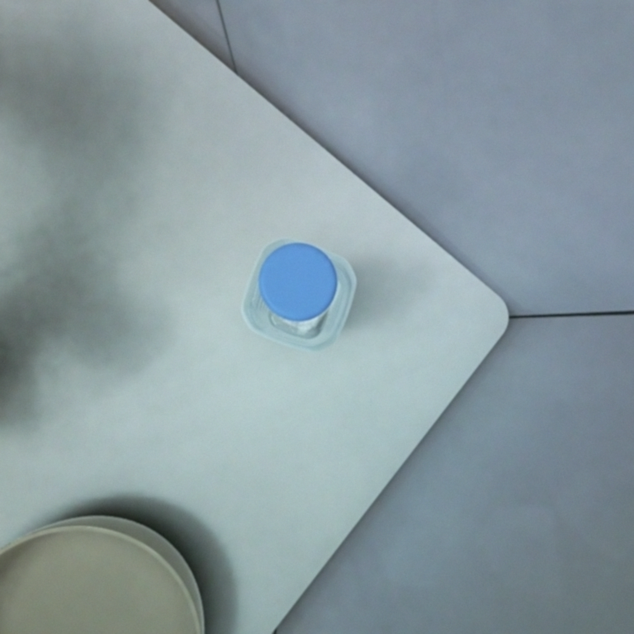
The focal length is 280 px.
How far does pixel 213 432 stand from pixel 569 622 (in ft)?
0.849

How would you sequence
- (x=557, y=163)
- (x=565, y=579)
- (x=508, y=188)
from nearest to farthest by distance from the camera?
(x=565, y=579) < (x=557, y=163) < (x=508, y=188)

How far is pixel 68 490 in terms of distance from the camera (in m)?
0.265

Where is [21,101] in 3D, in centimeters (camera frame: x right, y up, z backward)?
(-28.6, 20.9, -27.3)

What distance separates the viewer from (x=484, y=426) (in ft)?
0.772

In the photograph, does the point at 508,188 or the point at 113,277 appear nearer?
the point at 508,188

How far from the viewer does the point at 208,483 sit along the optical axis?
0.893 ft

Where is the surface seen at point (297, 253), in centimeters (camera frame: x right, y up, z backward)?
(-0.7, 2.4, -10.9)

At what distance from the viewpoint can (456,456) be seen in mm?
237

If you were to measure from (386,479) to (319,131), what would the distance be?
35.6 cm

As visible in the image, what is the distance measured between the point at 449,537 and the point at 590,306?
7.88 inches

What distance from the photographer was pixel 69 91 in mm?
276

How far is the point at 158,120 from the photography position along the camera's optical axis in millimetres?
280

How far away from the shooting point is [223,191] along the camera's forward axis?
28.1 cm

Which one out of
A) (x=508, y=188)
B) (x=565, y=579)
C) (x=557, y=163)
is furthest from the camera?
(x=508, y=188)

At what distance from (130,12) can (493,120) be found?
1.197 ft

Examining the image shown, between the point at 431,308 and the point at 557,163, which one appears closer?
the point at 557,163

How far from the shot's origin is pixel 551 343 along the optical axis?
0.776 feet

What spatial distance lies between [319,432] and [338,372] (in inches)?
2.41

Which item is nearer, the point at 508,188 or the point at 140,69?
the point at 508,188

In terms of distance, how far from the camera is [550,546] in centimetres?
14.5

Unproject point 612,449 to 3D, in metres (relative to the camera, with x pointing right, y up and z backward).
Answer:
(0.158, -0.071, -0.151)

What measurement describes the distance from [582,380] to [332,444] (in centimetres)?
20.4
